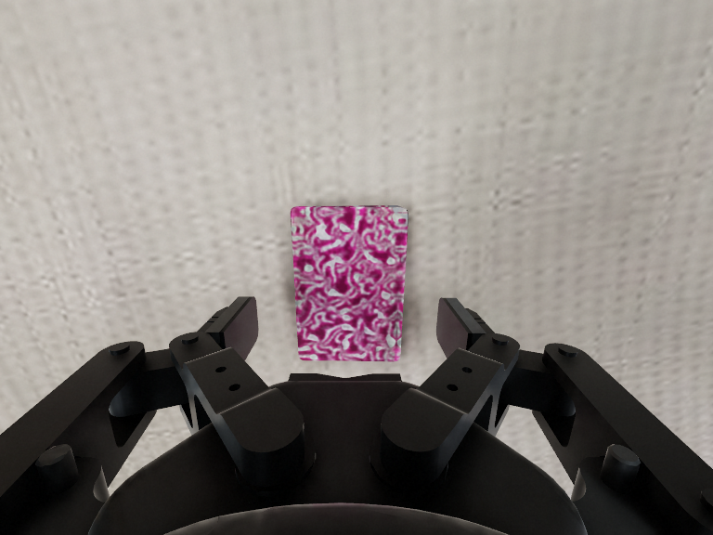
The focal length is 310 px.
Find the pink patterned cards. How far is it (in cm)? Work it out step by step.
Position in the image: (362, 256)
Edges: (349, 207), (349, 361)
Apparent span = 361 - 207 = 154 px
True span ~ 8.7 cm
Distance from the camera = focal length * true span / apparent span = 310 * 8.7 / 154 = 17.5 cm
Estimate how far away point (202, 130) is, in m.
0.149
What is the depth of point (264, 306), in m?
0.176
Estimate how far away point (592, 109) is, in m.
0.149
